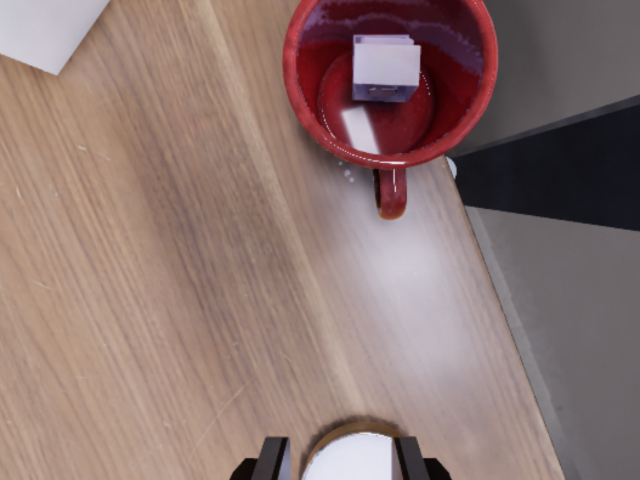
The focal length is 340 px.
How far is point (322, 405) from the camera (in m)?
0.232
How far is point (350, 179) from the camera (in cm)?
22.7
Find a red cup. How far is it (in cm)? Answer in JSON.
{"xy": [373, 133], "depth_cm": 22.0}
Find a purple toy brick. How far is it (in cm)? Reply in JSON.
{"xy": [391, 78], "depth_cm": 16.4}
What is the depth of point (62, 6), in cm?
20.3
